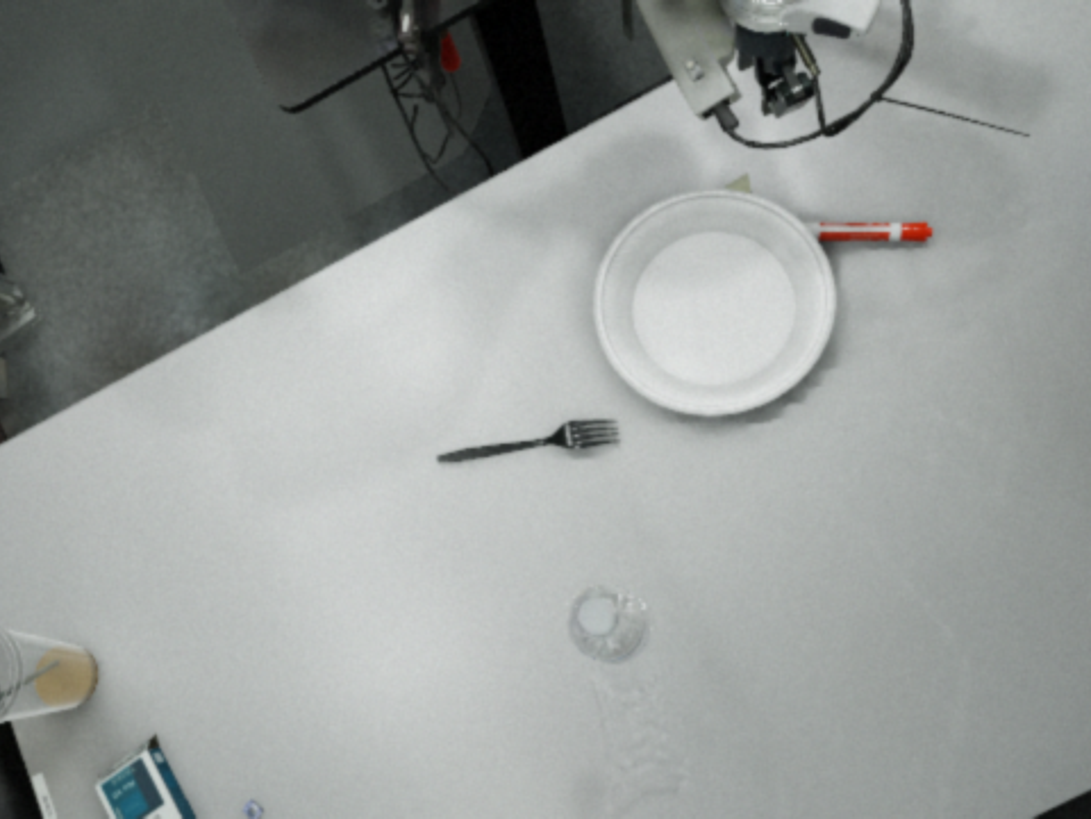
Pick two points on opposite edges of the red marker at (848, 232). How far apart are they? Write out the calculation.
Real size: about 8.2 cm
Endpoints: (811, 232), (901, 232)
Apparent size = 901 - 811 = 90 px
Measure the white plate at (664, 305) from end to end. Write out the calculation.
Real size: about 22.6 cm
Endpoints: (593, 302), (836, 302)
Apparent size = 836 - 593 = 243 px
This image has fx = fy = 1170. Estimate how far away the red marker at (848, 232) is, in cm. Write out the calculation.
Distance = focal length * real size / apparent size = 1170 * 8.2 / 90 = 106.6 cm
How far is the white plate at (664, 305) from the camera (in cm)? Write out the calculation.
Distance = focal length * real size / apparent size = 1170 * 22.6 / 243 = 108.8 cm
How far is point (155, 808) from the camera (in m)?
1.11
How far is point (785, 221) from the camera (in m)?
1.12
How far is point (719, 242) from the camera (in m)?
1.15
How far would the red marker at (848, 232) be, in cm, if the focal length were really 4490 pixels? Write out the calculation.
Distance = focal length * real size / apparent size = 4490 * 8.2 / 90 = 409.1 cm
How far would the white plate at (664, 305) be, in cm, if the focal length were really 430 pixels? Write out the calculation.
Distance = focal length * real size / apparent size = 430 * 22.6 / 243 = 40.0 cm
